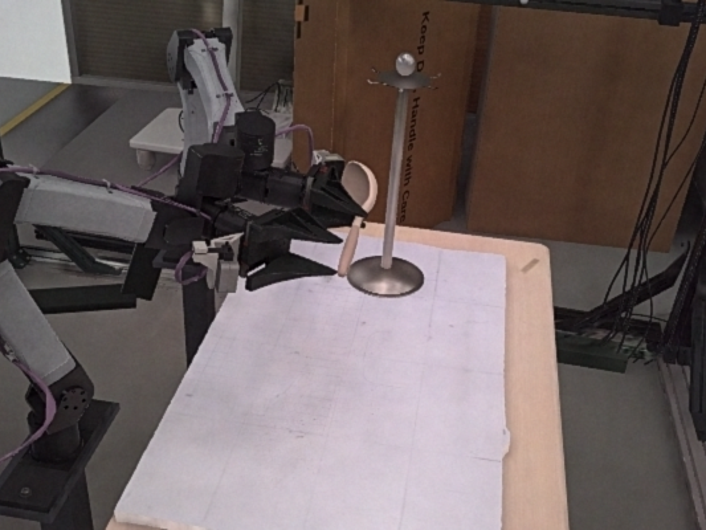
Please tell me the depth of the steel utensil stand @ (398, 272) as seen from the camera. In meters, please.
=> 1.6 m
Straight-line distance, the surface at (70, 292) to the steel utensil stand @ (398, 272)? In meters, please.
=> 0.8 m
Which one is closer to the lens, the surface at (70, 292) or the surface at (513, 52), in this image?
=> The surface at (70, 292)
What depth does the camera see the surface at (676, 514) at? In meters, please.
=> 2.0 m
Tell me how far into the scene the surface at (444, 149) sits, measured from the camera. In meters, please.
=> 3.0 m
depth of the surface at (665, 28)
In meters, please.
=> 2.7 m
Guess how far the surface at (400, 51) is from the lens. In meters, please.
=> 2.6 m
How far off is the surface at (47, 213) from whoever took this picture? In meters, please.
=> 1.0 m
